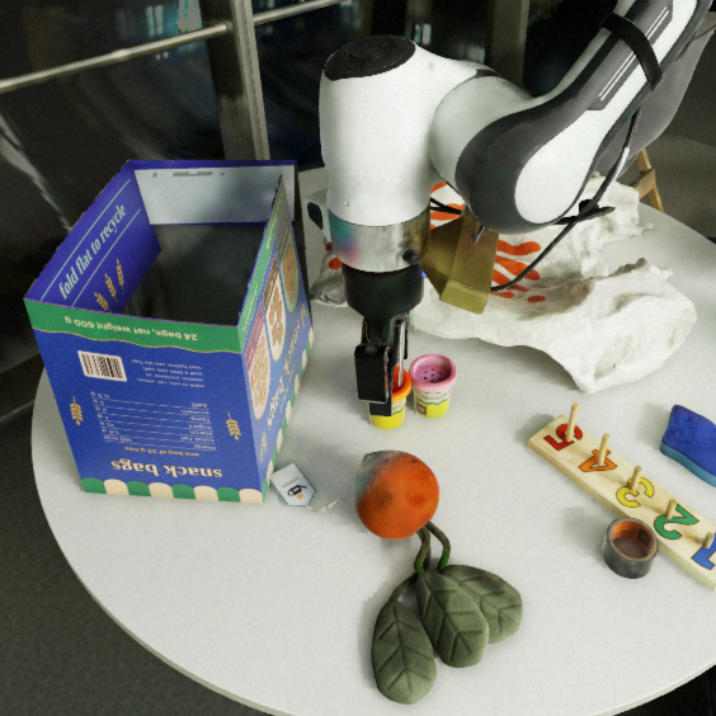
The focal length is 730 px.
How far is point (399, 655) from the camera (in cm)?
57.4
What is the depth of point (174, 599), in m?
0.616
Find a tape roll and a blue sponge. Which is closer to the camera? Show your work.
Tape roll: pixel (615, 530), depth ≈ 66.8 cm
Blue sponge: pixel (701, 438), depth ≈ 75.9 cm
Comparison: 66.8 < 75.9
Closer to the camera: tape roll
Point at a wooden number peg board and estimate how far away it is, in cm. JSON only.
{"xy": [560, 442], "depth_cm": 75.4}
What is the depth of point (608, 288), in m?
0.835
